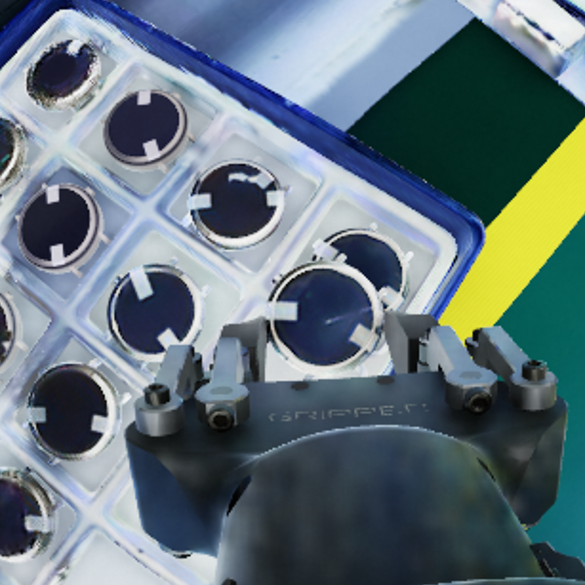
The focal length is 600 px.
Operator: For pixel (260, 263) and pixel (342, 124), which is farther from the camera?
Robot: pixel (342, 124)
Operator: Please tell me the depth of pixel (33, 563) as seen from the camera. (Unit: centimeters)
Robot: 24.4
Operator: So how far away from us is pixel (408, 218) in this picture? (Unit: centimeters)
Robot: 26.8
Operator: Depth estimate for pixel (44, 469), please. (Unit: centimeters)
Robot: 24.5
Operator: I want to know how far pixel (408, 218) is from pixel (44, 469). (Unit: centimeters)
Robot: 20.1
Operator: What is the distance between the camera and pixel (193, 307)? (Unit: centimeters)
Robot: 25.9
